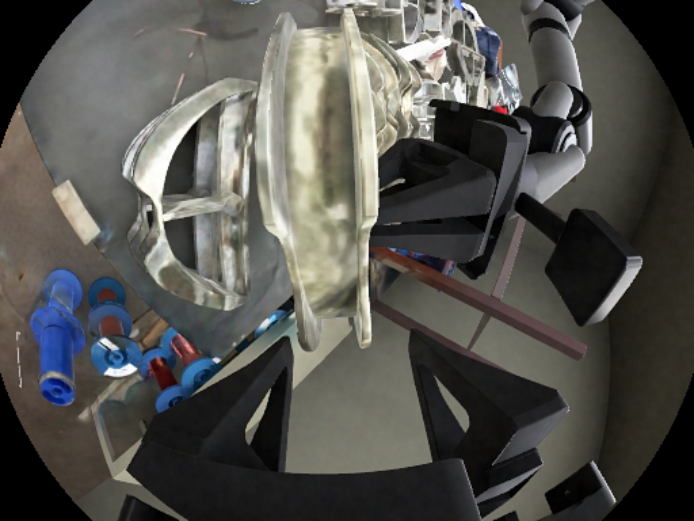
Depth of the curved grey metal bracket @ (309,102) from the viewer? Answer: Estimated at 0.068 m.
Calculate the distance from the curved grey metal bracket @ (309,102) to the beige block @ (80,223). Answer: About 0.193 m, straight-line.
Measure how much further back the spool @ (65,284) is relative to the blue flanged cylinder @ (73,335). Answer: 0.108 m farther.
